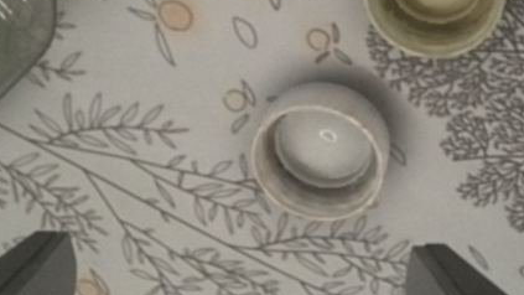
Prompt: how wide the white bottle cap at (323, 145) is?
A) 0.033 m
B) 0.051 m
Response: A

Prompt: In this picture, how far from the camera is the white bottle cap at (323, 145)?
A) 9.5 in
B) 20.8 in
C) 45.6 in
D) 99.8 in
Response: A

